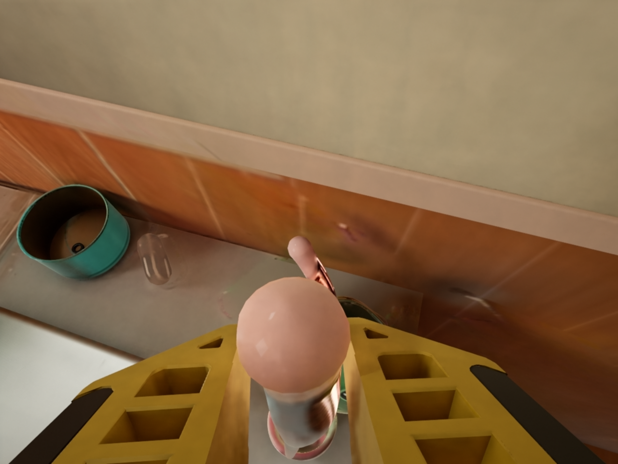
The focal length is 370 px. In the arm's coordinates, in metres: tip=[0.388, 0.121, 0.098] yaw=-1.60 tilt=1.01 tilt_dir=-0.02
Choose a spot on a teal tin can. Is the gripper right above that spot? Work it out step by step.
Teal tin can: at (49, 241)
Going straight down, the gripper lands at: (305, 380)
Gap right in the image ≈ -0.247 m
Gap up in the image ≈ 0.149 m
Image right, in the arm's axes = (cos(yaw), sin(yaw)) = (cos(-1.60), sin(-1.60)) = (-0.029, -1.000)
Image up, in the arm's axes = (-sin(yaw), cos(yaw)) = (1.000, -0.029)
Move = gap right × image right + gap up × image up = -0.247 × (-0.029, -1.000) + 0.149 × (1.000, -0.029) = (0.156, 0.243) m
Goal = tip + move = (0.388, 0.121) + (0.156, 0.243) = (0.544, 0.364) m
Distance to move = √(0.156² + 0.243²) = 0.289 m
Lined up (within 0.02 m)? 0.289 ≥ 0.02, so no
